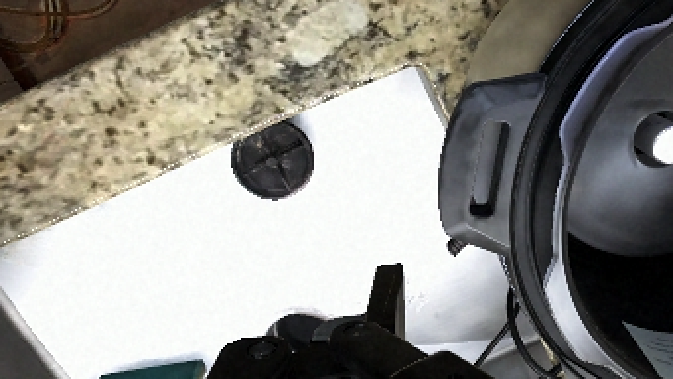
| camera range to the point at (640, 194) | 0.321m. |
| dist the point at (478, 143) to the black power cord at (547, 378) | 0.329m. |
| more distant of the black power cord at (547, 378) / the point at (318, 38) | The black power cord at (547, 378). |
